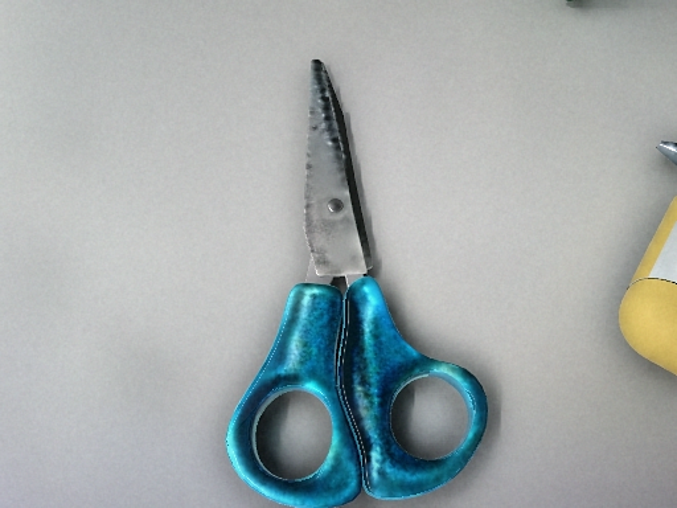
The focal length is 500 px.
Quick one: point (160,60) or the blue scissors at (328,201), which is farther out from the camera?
point (160,60)
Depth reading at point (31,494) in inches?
4.9 in
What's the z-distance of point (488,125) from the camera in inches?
6.3 in
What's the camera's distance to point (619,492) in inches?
4.6 in
